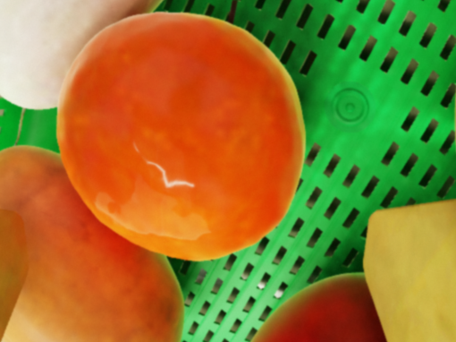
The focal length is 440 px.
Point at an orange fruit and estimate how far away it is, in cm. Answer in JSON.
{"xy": [140, 155], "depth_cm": 8.0}
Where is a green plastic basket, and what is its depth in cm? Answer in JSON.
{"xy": [341, 94], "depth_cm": 12.0}
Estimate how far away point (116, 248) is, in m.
0.118
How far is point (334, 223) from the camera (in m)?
0.134
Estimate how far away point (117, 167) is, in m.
0.087
